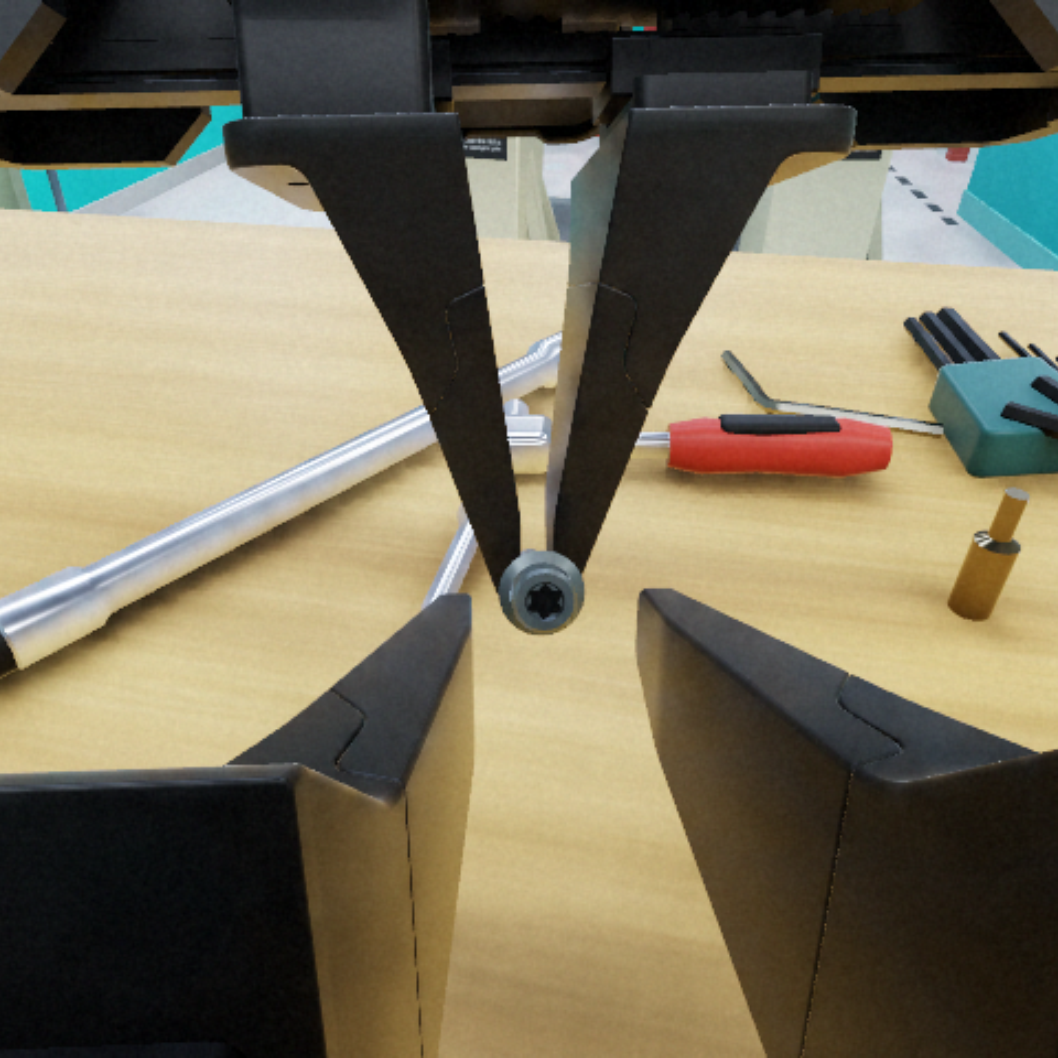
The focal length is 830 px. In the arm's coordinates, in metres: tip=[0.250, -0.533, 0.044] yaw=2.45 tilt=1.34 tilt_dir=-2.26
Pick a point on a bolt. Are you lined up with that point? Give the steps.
Bolt: pixel (541, 578)
Spot straight below the gripper: (535, 960)
Offset right in the image ≈ 0.000 m
Offset up in the image ≈ 0.010 m
Image right, in the arm's axes = (cos(yaw), sin(yaw)) = (cos(2.45), sin(2.45)) = (-0.770, 0.638)
Image up, in the arm's axes = (-sin(yaw), cos(yaw)) = (-0.638, -0.770)
Move = offset right * image right + offset up * image up = 0.000 * (-0.770, 0.638) + 0.010 * (-0.638, -0.770) = (-0.006, -0.008) m
New position = tip + move = (0.250, -0.533) + (-0.006, -0.008) = (0.244, -0.541) m
Distance to move = sqrt((-0.006)^2 + (-0.008)^2) = 0.010 m
Lined up (within 0.02 m)? 0.010 < 0.02, so yes
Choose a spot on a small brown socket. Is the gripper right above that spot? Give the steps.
Small brown socket: pixel (970, 583)
Spot straight below the gripper: (535, 960)
Offset right in the image ≈ 0.132 m
Offset up in the image ≈ 0.096 m
Image right, in the arm's axes = (cos(yaw), sin(yaw)) = (cos(2.45), sin(2.45)) = (-0.770, 0.638)
Image up, in the arm's axes = (-sin(yaw), cos(yaw)) = (-0.638, -0.770)
Move = offset right * image right + offset up * image up = 0.132 * (-0.770, 0.638) + 0.096 * (-0.638, -0.770) = (-0.163, 0.010) m
New position = tip + move = (0.250, -0.533) + (-0.163, 0.010) = (0.087, -0.523) m
Distance to move = sqrt((-0.163)^2 + 0.010^2) = 0.163 m
Lined up (within 0.02 m)? 0.163 >= 0.02, so no
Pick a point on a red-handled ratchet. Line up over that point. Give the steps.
Red-handled ratchet: pixel (843, 452)
Spot straight below the gripper: (535, 960)
Offset right in the image ≈ 0.121 m
Offset up in the image ≈ 0.165 m
Image right, in the arm's axes = (cos(yaw), sin(yaw)) = (cos(2.45), sin(2.45)) = (-0.770, 0.638)
Image up, in the arm's axes = (-sin(yaw), cos(yaw)) = (-0.638, -0.770)
Move = offset right * image right + offset up * image up = 0.121 * (-0.770, 0.638) + 0.165 * (-0.638, -0.770) = (-0.198, -0.050) m
New position = tip + move = (0.250, -0.533) + (-0.198, -0.050) = (0.052, -0.583) m
Distance to move = sqrt((-0.198)^2 + (-0.050)^2) = 0.204 m
Lined up already (within 0.02 m)? 0.204 >= 0.02, so no
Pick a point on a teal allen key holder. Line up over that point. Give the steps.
Teal allen key holder: pixel (1037, 397)
Spot straight below the gripper: (535, 960)
Offset right in the image ≈ 0.208 m
Offset up in the image ≈ 0.198 m
Image right, in the arm's axes = (cos(yaw), sin(yaw)) = (cos(2.45), sin(2.45)) = (-0.770, 0.638)
Image up, in the arm's axes = (-sin(yaw), cos(yaw)) = (-0.638, -0.770)
Move = offset right * image right + offset up * image up = 0.208 * (-0.770, 0.638) + 0.198 * (-0.638, -0.770) = (-0.286, -0.020) m
New position = tip + move = (0.250, -0.533) + (-0.286, -0.020) = (-0.036, -0.553) m
Distance to move = sqrt((-0.286)^2 + (-0.020)^2) = 0.287 m
Lined up already (within 0.02 m)? 0.287 >= 0.02, so no
